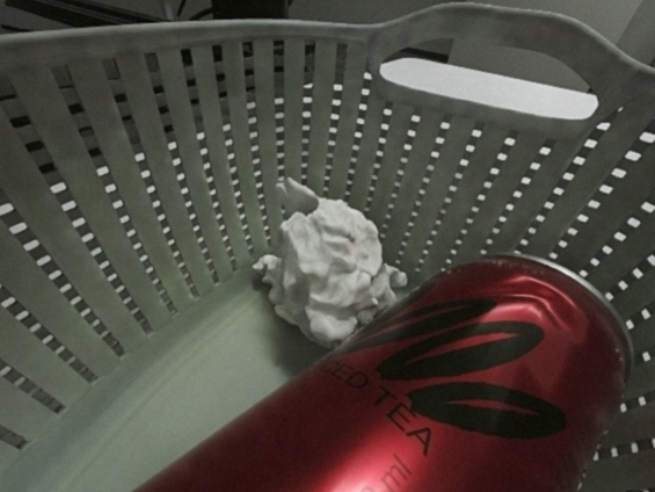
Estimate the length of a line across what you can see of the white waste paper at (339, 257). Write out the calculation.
Actual size ≈ 3.3 cm
Edges: (285, 264), (381, 252)
Size in pixels = sqrt((381 - 285)^2 + (264 - 252)^2) = 97 px
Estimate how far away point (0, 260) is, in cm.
7.1
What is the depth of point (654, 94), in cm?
8.1
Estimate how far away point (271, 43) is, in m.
0.105
